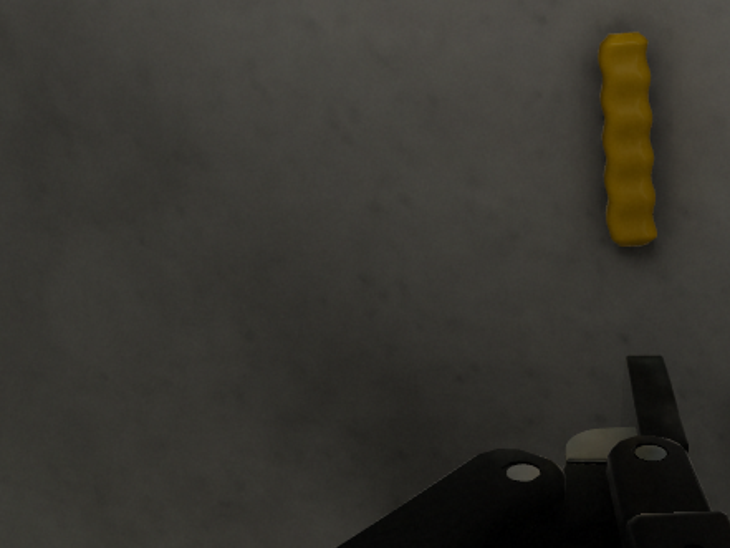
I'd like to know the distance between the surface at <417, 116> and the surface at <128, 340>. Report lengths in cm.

11.0 cm

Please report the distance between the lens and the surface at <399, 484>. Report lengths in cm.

24.3 cm

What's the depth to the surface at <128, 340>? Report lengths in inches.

9.9 in

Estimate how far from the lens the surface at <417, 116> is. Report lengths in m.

0.210 m

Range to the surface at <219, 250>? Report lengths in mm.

235 mm

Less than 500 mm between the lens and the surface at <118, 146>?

Yep

